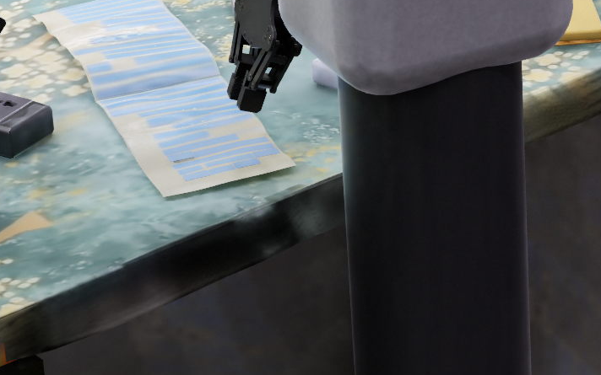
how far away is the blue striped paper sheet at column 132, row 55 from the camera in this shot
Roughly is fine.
around 9 ft
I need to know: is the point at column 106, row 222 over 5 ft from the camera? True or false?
true
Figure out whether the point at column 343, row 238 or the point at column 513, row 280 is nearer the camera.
the point at column 513, row 280
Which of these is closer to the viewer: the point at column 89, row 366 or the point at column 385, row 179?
the point at column 385, row 179
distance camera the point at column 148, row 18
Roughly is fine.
around 9 ft
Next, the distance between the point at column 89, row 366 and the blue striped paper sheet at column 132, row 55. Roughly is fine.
around 2 ft
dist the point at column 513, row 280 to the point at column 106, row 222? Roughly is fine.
around 1 ft
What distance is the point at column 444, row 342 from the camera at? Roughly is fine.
around 8 ft
